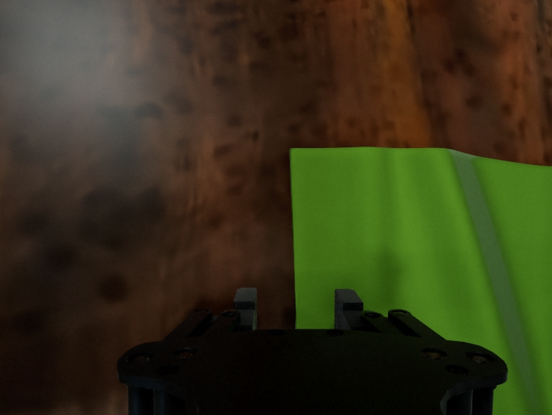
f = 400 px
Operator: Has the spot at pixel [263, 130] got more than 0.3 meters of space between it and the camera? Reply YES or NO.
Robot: NO.
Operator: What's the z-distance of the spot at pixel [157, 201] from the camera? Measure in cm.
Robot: 18.0 centimeters.
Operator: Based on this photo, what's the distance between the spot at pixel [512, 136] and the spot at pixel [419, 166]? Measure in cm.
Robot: 7.5 centimeters.
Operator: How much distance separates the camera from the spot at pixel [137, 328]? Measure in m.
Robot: 0.167 meters.
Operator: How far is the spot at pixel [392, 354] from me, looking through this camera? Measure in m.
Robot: 0.097 meters.
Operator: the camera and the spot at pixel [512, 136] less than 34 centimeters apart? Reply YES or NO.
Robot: YES.
